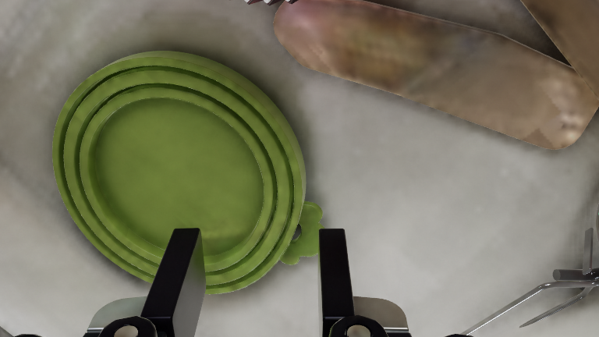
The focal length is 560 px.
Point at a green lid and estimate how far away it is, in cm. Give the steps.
Position in the image: (168, 128)
Edges: (128, 56), (234, 290)
Span in the image = sqrt((234 - 128)**2 + (290 - 56)**2) = 257 px
Physical span ~ 9.6 cm
Distance = focal length * physical span / span in the image = 560 * 9.6 / 257 = 20.9 cm
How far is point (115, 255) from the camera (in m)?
0.222
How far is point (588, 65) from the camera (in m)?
0.162
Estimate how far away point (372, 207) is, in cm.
20.2
